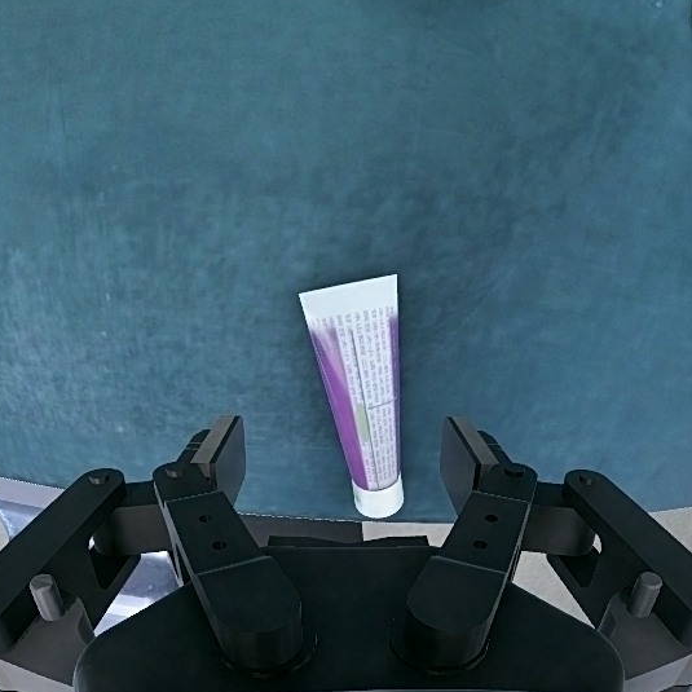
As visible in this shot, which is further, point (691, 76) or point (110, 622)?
point (110, 622)

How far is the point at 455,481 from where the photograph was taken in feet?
0.441

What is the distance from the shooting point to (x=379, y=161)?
22.8 cm

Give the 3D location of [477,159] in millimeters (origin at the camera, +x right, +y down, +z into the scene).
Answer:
(68, -97, 229)

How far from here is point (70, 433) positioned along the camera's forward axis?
30.5cm

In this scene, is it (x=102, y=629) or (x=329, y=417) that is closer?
(x=329, y=417)

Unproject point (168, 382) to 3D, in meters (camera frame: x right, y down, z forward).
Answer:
(-0.112, 0.022, 0.287)

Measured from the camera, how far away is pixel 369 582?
7.3cm

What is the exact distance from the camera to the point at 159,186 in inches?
8.96

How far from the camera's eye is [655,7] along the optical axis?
0.181m

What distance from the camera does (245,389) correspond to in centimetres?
29.2

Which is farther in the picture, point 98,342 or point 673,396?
point 673,396

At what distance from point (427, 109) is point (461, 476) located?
0.177 m

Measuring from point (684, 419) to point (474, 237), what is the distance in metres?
0.259

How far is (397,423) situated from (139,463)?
7.50 inches

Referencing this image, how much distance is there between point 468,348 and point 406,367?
4.0 cm

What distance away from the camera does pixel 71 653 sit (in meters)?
0.057
